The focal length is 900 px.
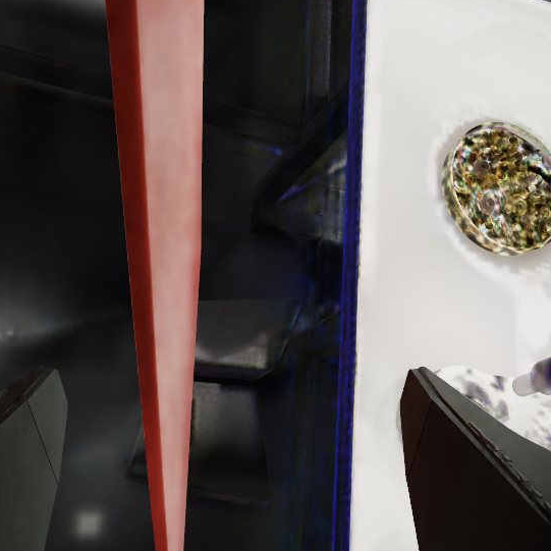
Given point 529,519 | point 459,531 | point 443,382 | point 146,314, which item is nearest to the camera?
point 529,519

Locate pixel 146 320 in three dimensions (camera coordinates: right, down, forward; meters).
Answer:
(-0.024, 0.008, 0.169)

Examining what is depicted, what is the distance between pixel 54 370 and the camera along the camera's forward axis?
0.143 meters

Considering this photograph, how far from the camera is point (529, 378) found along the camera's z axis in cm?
42.9

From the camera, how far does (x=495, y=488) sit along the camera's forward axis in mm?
98

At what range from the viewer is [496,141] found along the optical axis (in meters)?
0.581

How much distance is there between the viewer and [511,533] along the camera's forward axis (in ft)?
0.305

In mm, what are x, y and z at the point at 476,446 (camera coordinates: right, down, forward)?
(24, 20, 105)

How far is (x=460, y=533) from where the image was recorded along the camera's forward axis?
113 millimetres

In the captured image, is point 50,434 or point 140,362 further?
point 140,362

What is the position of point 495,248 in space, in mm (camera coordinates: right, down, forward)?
(137, -17, 558)

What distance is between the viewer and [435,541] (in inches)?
4.97

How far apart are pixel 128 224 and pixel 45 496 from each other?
4.5cm

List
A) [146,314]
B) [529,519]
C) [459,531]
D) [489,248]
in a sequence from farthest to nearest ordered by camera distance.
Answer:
[489,248], [146,314], [459,531], [529,519]

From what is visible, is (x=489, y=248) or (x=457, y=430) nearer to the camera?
(x=457, y=430)

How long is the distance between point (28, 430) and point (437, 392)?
0.058 metres

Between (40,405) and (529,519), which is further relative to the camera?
(40,405)

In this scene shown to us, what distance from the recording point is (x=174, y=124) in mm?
210

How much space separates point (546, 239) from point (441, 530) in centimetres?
48.0

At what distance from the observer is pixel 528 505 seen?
0.289 ft

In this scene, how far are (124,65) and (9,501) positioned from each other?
60 mm

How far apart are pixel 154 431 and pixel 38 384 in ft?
0.246
